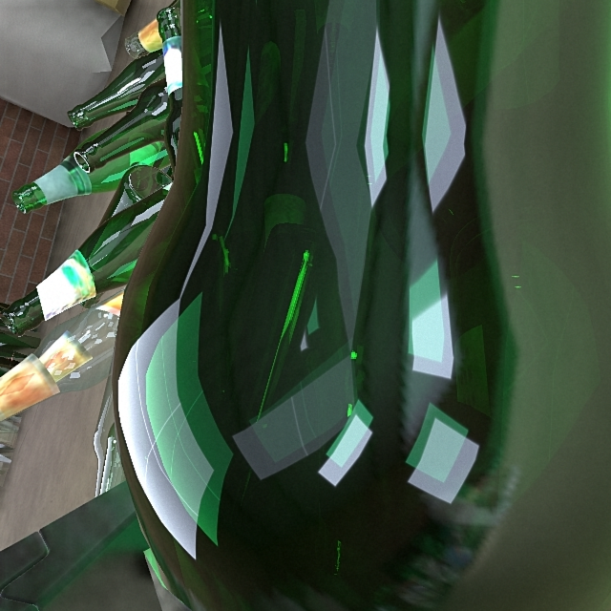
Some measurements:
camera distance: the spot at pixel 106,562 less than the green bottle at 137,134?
yes

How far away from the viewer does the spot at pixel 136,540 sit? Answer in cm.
It's about 7.5 cm away.

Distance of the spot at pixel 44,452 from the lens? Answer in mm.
Estimated at 1384 mm.

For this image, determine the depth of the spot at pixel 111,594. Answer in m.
0.067 m or so.

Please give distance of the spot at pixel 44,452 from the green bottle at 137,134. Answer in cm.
Roughly 105.2 cm.

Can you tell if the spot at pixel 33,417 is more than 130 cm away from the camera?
yes

